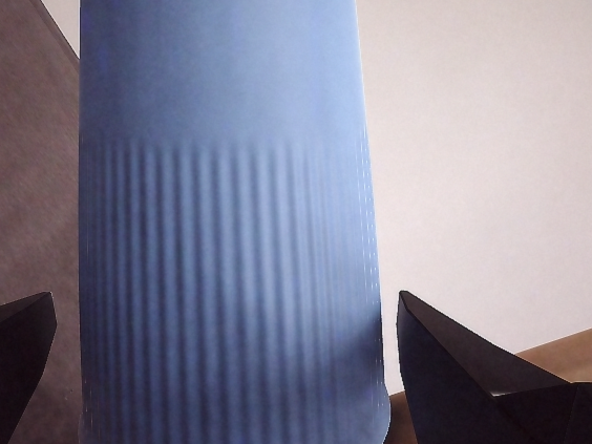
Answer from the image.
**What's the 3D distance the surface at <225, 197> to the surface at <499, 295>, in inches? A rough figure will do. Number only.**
26

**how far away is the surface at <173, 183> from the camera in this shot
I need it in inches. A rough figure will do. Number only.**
4

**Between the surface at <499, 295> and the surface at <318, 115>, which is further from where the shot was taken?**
surface at <499, 295>

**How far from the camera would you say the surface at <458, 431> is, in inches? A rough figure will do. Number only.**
4

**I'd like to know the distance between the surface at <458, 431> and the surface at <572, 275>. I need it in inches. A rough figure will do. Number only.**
27

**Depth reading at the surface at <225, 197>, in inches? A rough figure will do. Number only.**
4

